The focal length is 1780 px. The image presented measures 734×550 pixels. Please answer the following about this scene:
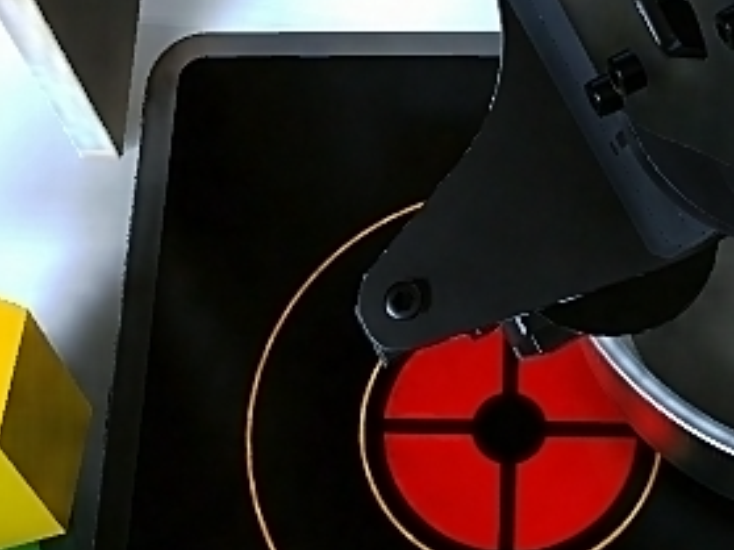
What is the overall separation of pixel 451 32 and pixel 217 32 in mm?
53

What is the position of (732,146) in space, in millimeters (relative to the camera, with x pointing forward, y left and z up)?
(146, -30, 11)

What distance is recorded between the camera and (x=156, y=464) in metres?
0.364

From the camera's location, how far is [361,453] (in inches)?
14.17

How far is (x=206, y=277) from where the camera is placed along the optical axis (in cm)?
37.9

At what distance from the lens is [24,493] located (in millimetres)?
303

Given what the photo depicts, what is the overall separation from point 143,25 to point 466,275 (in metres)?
0.202

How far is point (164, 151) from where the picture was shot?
39.2 centimetres

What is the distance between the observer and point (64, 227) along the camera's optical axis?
1.282ft

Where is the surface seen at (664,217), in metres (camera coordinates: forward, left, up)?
(0.211, -0.035, 0.007)

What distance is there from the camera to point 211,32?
1.322 feet

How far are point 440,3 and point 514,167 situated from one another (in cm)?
18.1

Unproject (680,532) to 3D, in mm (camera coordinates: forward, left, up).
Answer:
(347, -61, -50)

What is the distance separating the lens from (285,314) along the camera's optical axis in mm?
374

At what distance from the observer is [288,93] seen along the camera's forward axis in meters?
0.394
